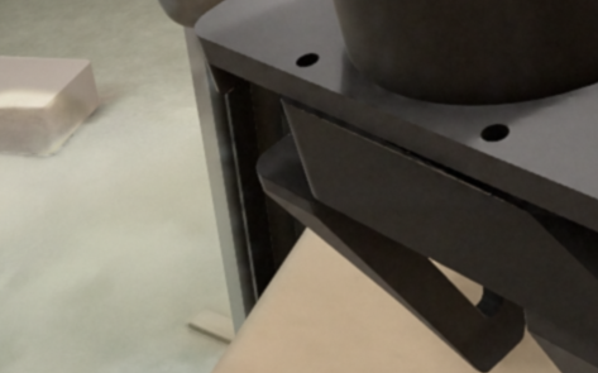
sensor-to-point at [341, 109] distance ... 16.7 cm
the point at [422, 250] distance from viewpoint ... 17.2 cm
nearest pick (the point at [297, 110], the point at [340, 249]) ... the point at [297, 110]
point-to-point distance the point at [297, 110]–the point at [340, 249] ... 4.5 cm
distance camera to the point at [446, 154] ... 15.2 cm
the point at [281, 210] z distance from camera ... 75.9 cm
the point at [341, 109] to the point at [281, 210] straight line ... 59.3 cm
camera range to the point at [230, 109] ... 69.8 cm
